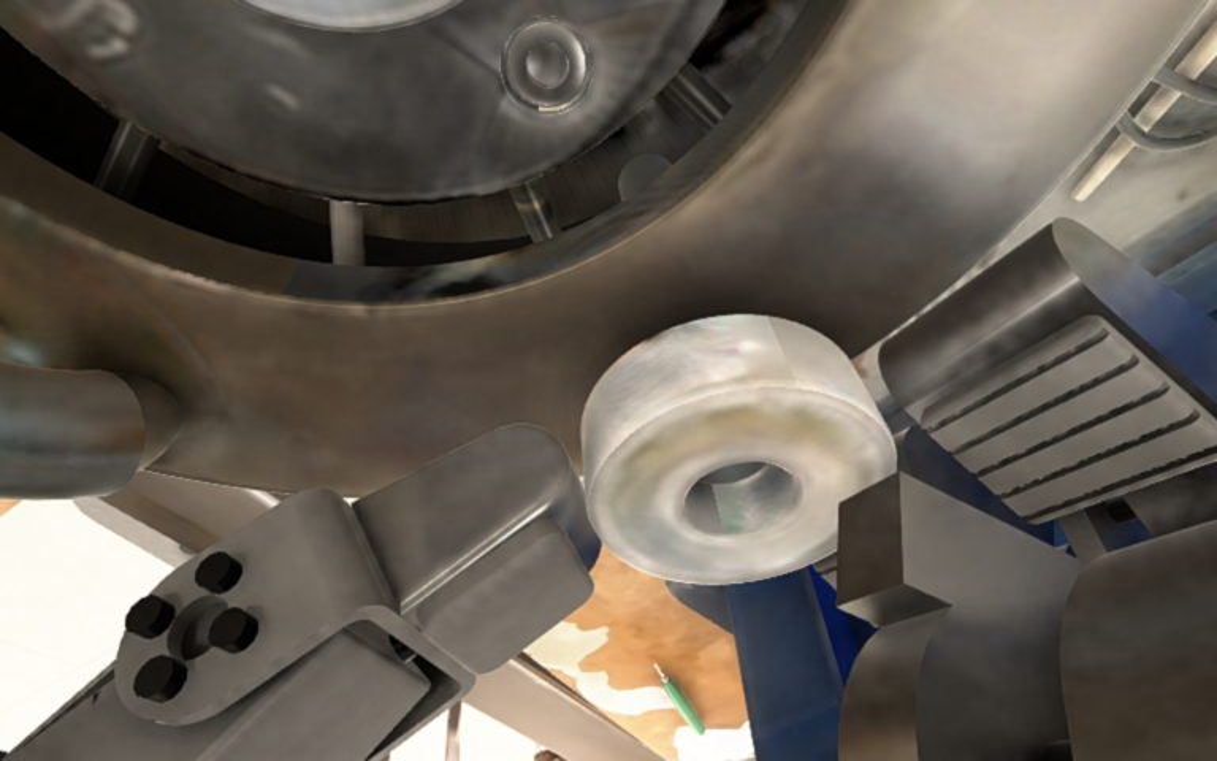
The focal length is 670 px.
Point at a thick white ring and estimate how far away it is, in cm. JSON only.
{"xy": [660, 387], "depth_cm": 7.2}
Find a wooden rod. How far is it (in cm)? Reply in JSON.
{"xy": [1079, 194], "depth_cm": 16.8}
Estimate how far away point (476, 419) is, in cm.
10.1
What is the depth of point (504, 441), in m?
0.079
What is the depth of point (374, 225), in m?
0.149
